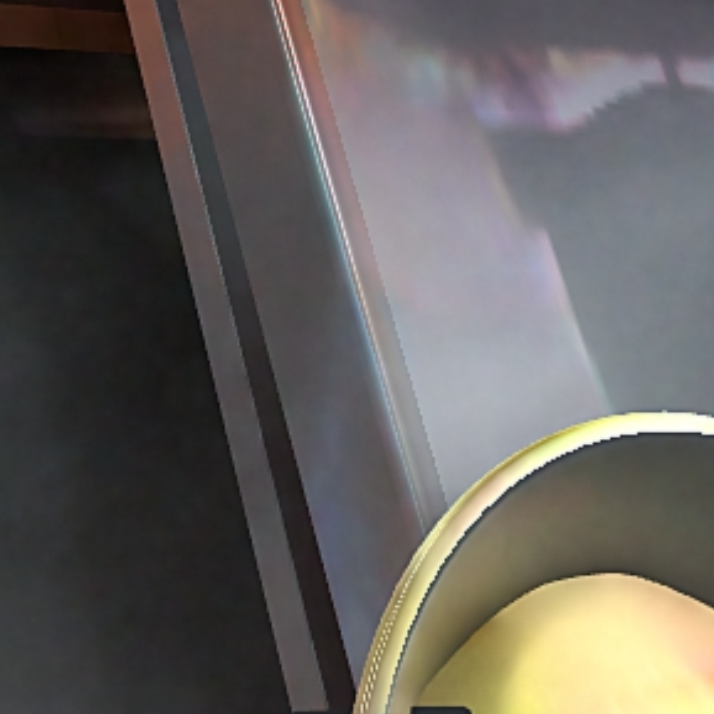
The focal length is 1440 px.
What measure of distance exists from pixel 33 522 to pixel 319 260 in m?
0.62

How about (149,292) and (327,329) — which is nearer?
(327,329)

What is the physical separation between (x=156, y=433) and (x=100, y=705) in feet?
0.60

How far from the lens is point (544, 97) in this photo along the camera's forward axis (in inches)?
12.61

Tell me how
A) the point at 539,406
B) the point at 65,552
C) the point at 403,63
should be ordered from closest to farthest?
the point at 539,406 → the point at 403,63 → the point at 65,552

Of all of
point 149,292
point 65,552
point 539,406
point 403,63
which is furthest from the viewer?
point 149,292

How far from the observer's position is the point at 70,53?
40.29 inches

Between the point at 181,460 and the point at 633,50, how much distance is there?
2.065 ft

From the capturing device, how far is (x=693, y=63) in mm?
349

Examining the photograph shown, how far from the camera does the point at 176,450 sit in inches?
36.61

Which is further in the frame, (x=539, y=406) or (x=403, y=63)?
(x=403, y=63)

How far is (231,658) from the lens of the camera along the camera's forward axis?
0.89 m

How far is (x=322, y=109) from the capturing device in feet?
0.95

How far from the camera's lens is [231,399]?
51.4 centimetres

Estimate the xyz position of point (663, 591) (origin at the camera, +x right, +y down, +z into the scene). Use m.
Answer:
(0.050, 0.038, 0.235)

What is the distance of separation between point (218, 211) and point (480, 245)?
24.8cm

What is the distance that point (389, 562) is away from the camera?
268mm

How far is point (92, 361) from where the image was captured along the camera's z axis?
3.047ft

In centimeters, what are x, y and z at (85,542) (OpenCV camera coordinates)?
(-16.7, 11.4, 87.4)

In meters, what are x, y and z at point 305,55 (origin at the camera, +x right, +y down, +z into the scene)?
(-0.011, -0.060, 0.292)

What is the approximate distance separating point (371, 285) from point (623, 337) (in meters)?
0.06

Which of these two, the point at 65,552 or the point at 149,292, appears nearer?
the point at 65,552

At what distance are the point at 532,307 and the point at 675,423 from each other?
0.268 feet
